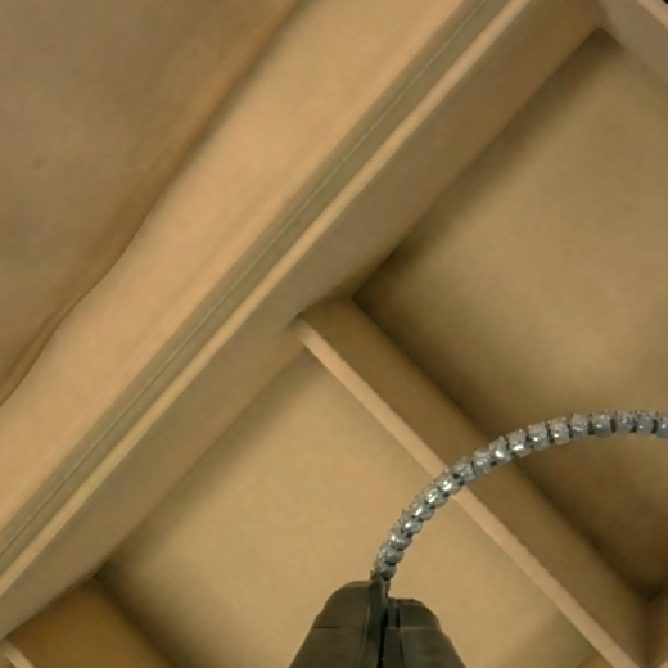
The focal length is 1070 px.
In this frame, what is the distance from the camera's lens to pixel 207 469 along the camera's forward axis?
21.6 cm

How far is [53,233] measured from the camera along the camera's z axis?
140mm

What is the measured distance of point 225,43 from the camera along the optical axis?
137 mm

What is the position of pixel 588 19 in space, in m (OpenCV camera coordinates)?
(0.042, -0.052, 0.173)

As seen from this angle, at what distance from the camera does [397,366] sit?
7.51 inches

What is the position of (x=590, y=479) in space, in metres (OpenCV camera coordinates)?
(0.047, 0.027, 0.193)

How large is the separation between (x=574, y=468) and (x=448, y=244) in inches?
1.85

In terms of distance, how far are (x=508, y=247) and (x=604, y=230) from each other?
17mm

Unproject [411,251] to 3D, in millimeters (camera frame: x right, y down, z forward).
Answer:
(15, -15, 199)

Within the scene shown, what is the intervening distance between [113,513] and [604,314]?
0.092m

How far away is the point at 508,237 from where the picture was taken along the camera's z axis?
19.3cm

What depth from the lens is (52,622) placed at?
208mm

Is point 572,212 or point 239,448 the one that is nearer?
point 572,212

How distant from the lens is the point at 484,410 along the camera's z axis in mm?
198

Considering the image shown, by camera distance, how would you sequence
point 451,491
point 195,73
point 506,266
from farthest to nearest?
point 506,266 > point 195,73 > point 451,491

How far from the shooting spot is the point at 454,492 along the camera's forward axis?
0.382 feet

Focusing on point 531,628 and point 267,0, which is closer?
point 267,0

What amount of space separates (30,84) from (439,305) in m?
0.098

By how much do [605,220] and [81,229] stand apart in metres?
0.093

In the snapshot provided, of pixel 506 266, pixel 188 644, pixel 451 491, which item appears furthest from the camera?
pixel 188 644

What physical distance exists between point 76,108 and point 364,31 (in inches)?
1.57

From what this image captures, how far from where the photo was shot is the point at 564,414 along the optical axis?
19.4 cm

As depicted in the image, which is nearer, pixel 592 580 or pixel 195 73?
pixel 195 73
